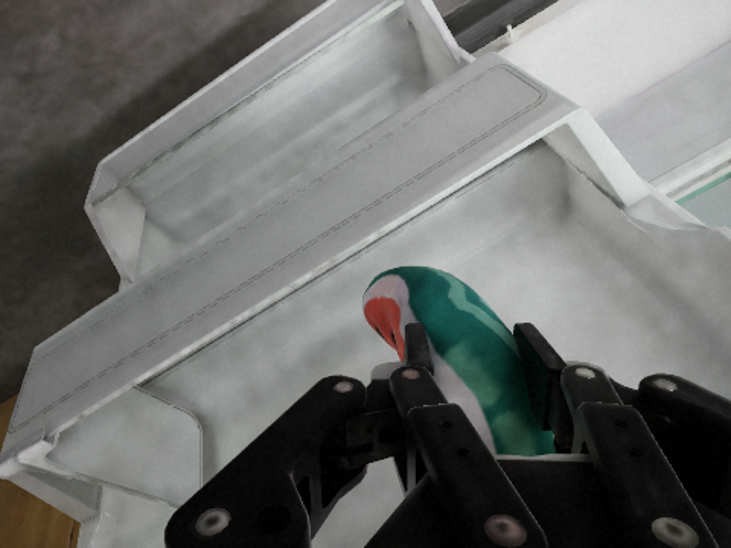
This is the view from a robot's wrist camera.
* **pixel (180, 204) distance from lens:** 637 mm
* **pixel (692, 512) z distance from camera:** 70 mm
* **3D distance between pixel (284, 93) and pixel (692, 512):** 593 mm
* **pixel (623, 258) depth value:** 317 mm
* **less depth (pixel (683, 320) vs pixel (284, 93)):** pixel (683, 320)
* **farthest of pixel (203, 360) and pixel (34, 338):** pixel (34, 338)
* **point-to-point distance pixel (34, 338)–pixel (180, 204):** 617 mm
